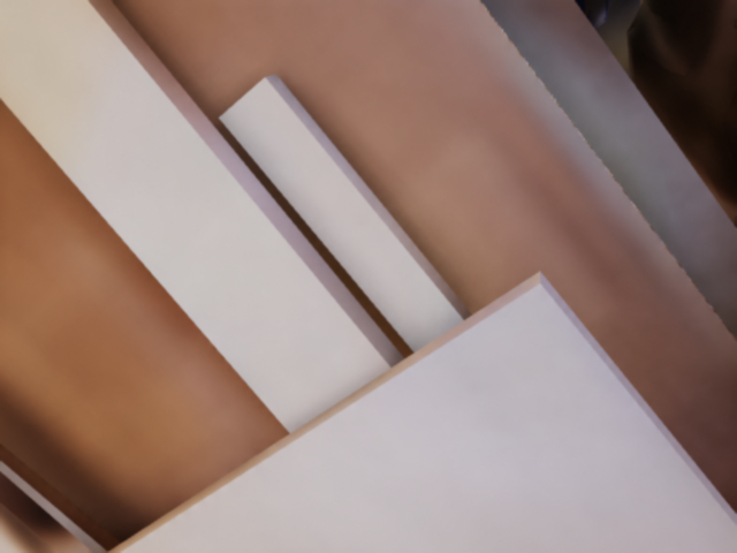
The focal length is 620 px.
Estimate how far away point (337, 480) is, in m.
0.310
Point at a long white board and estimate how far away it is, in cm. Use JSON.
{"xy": [204, 245], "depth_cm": 30.1}
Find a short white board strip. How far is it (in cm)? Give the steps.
Position in the image: (263, 123)
Edges: (318, 237), (372, 192)
Span in the image = sqrt((372 - 318)^2 + (237 - 192)^2) = 70 px
Actual span ≈ 3.5 cm
Distance from the camera = focal length * actual span / span in the image = 620 * 3.5 / 70 = 31.0 cm
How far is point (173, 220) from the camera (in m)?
0.301
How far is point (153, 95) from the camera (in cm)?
27.8
